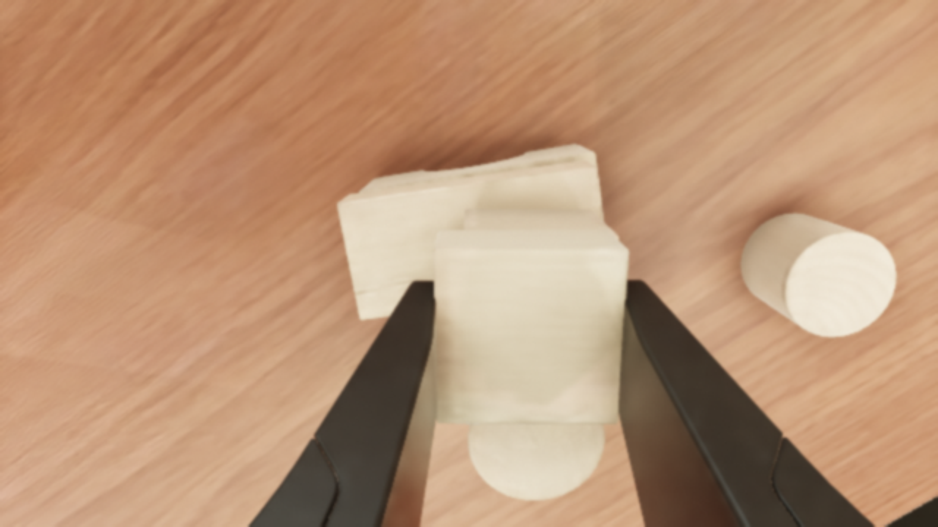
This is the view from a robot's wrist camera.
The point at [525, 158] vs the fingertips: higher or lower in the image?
In the image, the point at [525, 158] appears higher than the fingertips.

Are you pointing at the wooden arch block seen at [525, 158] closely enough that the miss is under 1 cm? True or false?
false

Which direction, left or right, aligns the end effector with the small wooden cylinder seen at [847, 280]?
That's right.

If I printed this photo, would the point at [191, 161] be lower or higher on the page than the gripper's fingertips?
In the photo, the point at [191, 161] appears higher than the gripper's fingertips.

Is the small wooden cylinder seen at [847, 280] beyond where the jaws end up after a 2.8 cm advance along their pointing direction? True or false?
true

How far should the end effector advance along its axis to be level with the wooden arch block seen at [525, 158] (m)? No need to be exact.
Estimated 0.07 m.

